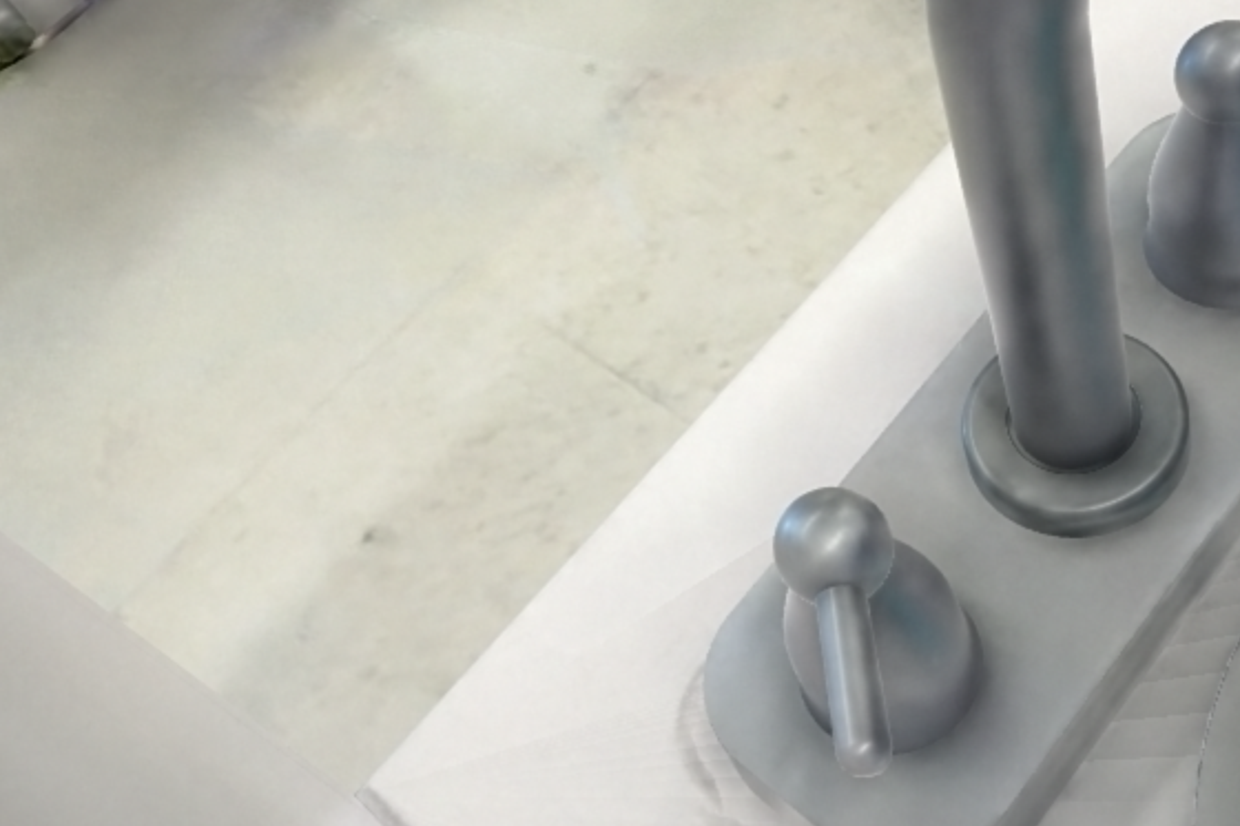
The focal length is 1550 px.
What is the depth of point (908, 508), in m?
0.266
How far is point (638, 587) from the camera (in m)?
0.290
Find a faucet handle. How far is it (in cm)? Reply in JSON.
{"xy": [844, 614], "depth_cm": 20.7}
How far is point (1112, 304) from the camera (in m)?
0.226
